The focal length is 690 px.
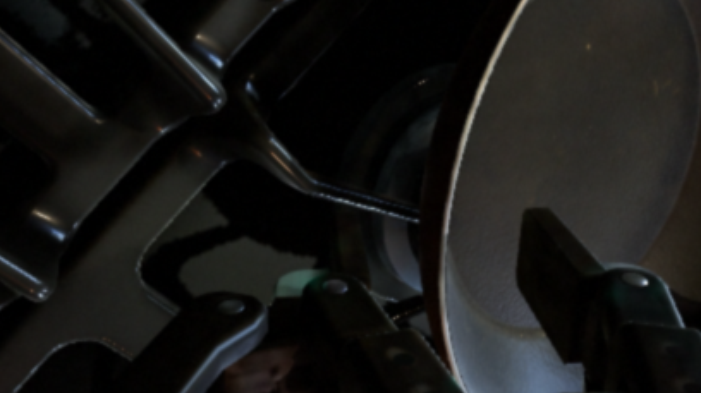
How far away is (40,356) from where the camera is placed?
0.196 metres

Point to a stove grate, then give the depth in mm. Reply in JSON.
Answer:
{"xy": [229, 9], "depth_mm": 196}

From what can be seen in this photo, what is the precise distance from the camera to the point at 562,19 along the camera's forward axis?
22.4 cm

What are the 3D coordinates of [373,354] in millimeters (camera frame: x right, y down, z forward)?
(3, 22, 95)

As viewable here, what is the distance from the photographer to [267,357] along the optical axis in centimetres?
11.6

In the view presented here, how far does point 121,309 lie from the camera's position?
20.5 cm

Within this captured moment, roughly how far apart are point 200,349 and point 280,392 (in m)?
0.022

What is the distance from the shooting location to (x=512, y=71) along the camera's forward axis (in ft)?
0.717

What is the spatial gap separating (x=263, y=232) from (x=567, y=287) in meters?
0.141

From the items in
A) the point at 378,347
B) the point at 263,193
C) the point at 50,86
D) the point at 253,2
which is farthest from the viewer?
the point at 263,193

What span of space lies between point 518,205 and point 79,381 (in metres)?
0.164

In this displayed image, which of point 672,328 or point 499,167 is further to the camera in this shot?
point 499,167

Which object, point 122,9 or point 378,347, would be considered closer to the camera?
point 378,347

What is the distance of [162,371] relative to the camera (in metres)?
0.099

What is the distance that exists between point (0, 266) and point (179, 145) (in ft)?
0.203

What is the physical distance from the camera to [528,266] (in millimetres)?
165

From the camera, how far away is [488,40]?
16.5 centimetres

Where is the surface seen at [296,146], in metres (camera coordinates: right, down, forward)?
(-0.020, -0.018, 0.255)
